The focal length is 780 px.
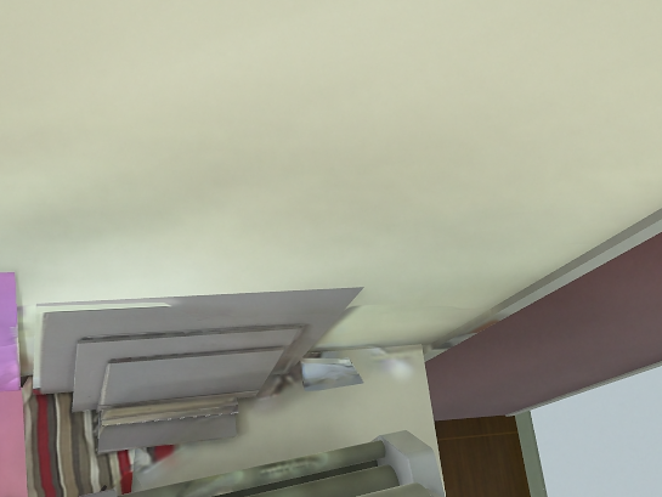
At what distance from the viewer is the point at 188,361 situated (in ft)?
3.783

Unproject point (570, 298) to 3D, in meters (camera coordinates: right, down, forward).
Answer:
(0.395, 0.082, 1.269)

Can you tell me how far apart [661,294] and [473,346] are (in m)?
0.379

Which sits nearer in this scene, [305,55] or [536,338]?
[305,55]

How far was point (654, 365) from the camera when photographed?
202.9 centimetres

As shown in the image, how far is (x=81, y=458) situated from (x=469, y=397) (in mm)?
1250

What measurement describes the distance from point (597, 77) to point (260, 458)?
3.000ft

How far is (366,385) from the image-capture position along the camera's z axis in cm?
142.0

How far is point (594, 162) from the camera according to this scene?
2.530ft

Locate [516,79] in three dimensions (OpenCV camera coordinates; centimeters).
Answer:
(14.3, -13.0, 59.4)

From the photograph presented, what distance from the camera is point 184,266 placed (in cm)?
87.9

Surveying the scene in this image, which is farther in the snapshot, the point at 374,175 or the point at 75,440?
the point at 75,440

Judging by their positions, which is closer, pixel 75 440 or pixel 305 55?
pixel 305 55

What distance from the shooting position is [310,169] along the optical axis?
69.1 cm

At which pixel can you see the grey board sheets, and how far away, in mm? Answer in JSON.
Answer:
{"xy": [101, 320], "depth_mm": 1003}

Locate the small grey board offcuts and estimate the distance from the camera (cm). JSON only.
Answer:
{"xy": [173, 434], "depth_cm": 125.4}

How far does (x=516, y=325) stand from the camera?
55.30 inches

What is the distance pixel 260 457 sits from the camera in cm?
131.0

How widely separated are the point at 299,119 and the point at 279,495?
2.204 ft
